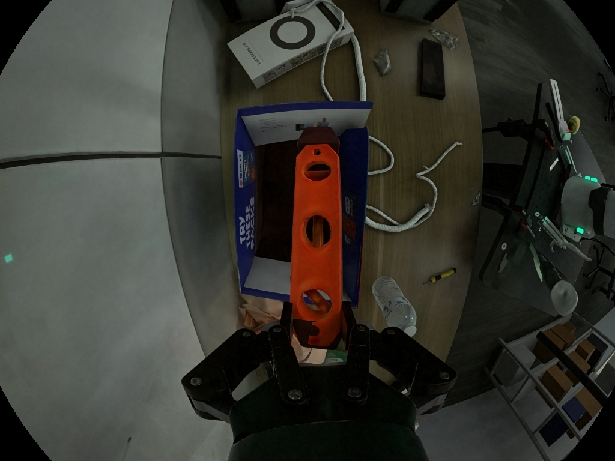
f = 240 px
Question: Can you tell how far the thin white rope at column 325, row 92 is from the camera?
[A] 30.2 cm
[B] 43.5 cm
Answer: [B] 43.5 cm

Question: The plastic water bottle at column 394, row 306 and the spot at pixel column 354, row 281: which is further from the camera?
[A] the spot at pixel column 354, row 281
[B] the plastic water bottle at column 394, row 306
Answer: [B] the plastic water bottle at column 394, row 306

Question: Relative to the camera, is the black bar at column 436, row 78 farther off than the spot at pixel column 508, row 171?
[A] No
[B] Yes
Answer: [A] No

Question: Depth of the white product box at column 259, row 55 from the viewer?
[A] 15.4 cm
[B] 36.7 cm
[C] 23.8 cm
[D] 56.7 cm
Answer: [B] 36.7 cm

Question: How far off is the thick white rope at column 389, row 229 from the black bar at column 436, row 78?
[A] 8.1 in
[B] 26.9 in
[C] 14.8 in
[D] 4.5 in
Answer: [C] 14.8 in

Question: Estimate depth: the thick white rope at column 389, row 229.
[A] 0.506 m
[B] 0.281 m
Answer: [A] 0.506 m

